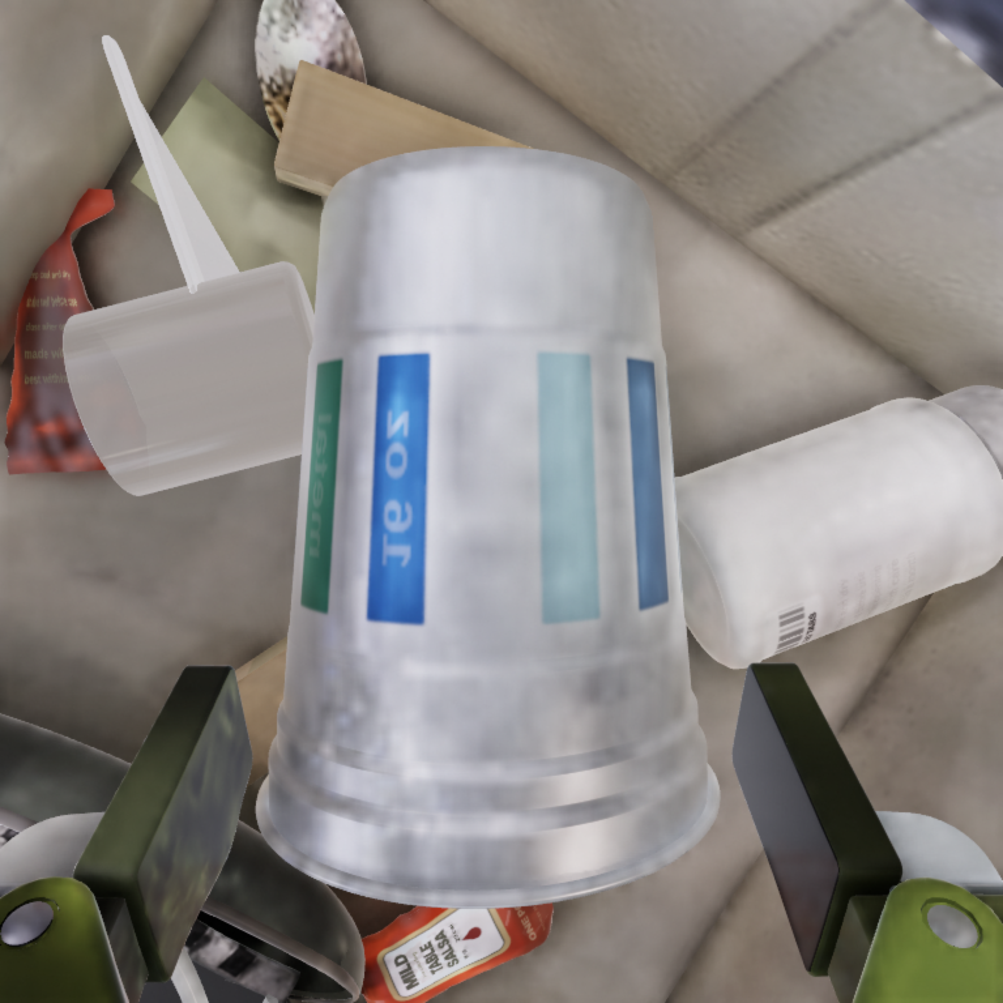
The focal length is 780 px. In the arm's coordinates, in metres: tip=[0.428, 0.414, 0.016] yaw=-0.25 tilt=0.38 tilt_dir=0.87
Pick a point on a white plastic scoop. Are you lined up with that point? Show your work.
White plastic scoop: at (170, 388)
Where the gripper would land: (447, 567)
Offset right in the image: about -0.061 m
Offset up in the image: about 0.047 m
Image right, in the arm's axes = (cos(yaw), sin(yaw)) = (cos(-0.25), sin(-0.25)) = (0.969, -0.247)
Image up, in the arm's axes = (-sin(yaw), cos(yaw)) = (0.247, 0.969)
Move = offset right * image right + offset up * image up = -0.061 * (0.969, -0.247) + 0.047 * (0.247, 0.969) = (-0.047, 0.061) m
Target = tip + move = (0.428, 0.414) + (-0.047, 0.061) = (0.381, 0.475) m
Distance to move = sqrt((-0.047)^2 + 0.061^2) = 0.077 m
Lined up (within 0.02 m)? 0.077 >= 0.02, so no
